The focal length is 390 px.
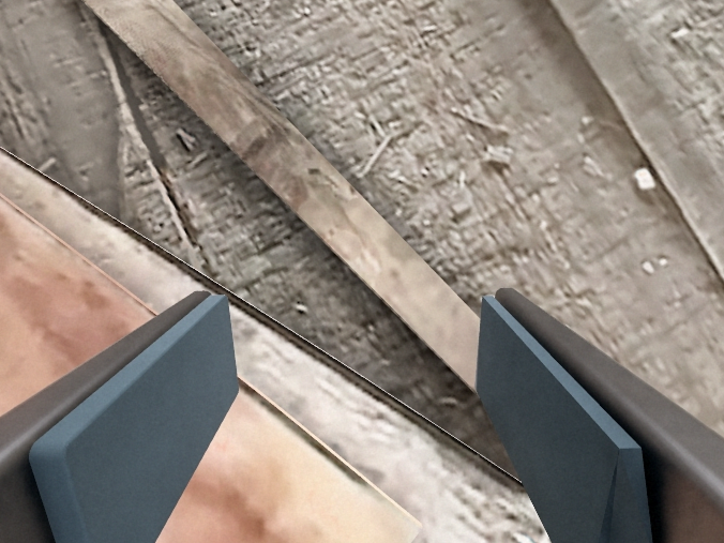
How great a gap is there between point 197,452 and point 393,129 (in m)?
0.161

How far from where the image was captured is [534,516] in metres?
0.132

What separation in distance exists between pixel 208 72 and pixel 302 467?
16.5 cm

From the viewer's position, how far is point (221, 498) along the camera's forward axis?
0.398ft

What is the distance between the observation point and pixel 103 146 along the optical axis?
175mm

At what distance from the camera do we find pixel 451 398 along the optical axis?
159 mm

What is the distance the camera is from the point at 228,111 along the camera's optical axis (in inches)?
6.66

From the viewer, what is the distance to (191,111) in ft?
0.593

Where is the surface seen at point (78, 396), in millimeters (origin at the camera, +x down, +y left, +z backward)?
(13, 30, -41)

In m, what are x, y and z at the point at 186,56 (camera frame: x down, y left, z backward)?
(-0.094, 0.076, -0.175)

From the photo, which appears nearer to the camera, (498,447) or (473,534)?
(473,534)

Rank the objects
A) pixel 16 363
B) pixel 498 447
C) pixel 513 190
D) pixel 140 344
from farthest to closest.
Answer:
pixel 513 190 > pixel 498 447 > pixel 16 363 > pixel 140 344

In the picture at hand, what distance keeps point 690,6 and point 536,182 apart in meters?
0.105

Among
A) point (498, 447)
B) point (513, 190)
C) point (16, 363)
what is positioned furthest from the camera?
point (513, 190)

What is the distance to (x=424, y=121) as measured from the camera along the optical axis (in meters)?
0.184

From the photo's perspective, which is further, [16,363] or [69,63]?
[69,63]

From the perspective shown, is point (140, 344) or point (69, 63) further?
point (69, 63)

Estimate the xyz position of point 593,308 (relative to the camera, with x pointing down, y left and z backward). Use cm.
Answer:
(1.6, -10.1, -16.5)

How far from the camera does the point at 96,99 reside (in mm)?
178

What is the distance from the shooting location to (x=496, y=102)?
0.605ft

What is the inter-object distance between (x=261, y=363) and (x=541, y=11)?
20.3cm

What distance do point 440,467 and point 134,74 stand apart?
0.694 ft

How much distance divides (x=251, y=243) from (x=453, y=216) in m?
0.091
